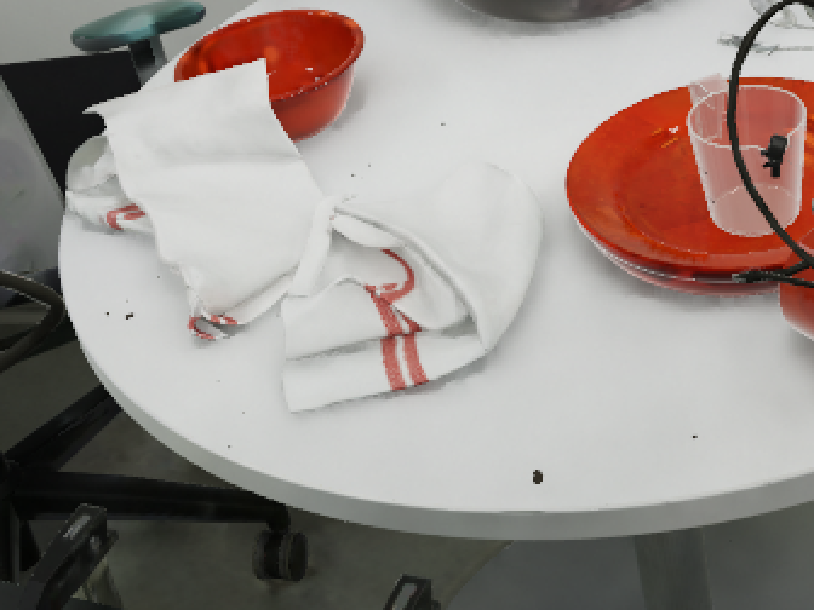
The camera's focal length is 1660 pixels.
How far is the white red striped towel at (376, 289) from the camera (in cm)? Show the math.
True size ≈ 19.1 cm
Endpoints: (281, 312), (539, 250)
Apparent size = √((539 - 281)² + (312 - 250)²) = 265 px
Distance = focal length × true size / apparent size = 1660 × 19.1 / 265 = 119.6 cm
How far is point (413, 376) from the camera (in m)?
1.11
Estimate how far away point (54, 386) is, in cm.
239.5
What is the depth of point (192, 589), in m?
2.02
